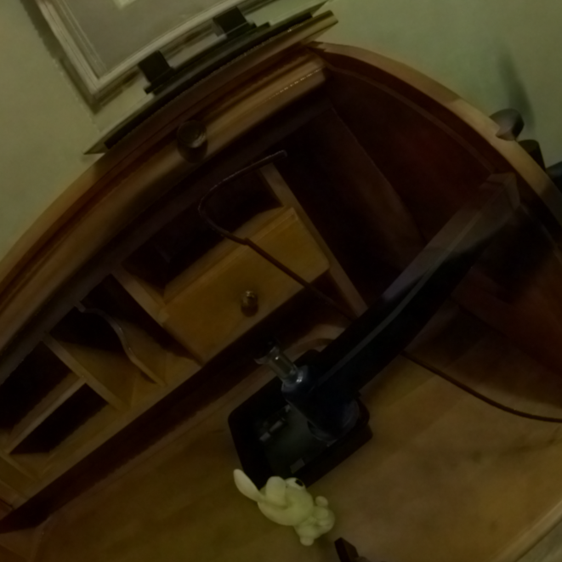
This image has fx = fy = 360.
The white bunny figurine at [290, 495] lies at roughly 0.301 metres from the camera.
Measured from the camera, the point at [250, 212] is 0.498 metres away.
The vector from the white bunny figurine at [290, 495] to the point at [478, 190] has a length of 0.308 metres.
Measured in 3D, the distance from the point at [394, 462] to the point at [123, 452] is 0.576 metres.
